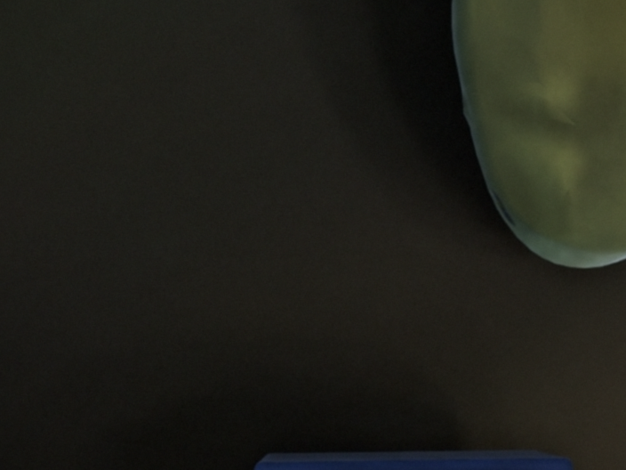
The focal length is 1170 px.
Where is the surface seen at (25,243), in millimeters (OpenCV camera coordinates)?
(-38, 1, 155)

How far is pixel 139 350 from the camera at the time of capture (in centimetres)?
15.3

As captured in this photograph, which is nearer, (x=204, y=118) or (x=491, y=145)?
(x=491, y=145)

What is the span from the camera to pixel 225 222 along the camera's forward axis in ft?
0.507

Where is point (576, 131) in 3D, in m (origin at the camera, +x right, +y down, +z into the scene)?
(0.026, -0.010, 0.113)

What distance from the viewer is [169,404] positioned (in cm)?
15.2

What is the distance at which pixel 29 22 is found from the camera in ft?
0.524

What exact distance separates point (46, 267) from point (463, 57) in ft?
0.216

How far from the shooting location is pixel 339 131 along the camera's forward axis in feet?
0.511

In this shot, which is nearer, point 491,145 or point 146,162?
point 491,145

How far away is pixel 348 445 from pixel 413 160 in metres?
0.038

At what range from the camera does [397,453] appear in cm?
12.9

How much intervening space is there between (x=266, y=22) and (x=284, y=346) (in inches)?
1.72

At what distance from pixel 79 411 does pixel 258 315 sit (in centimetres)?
2.6

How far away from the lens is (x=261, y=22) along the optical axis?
15.8 cm

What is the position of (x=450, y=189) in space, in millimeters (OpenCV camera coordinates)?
(18, -6, 154)

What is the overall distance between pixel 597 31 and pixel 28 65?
0.269ft

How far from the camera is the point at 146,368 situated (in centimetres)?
15.2

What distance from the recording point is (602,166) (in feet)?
0.375

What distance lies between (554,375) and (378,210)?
0.103 feet
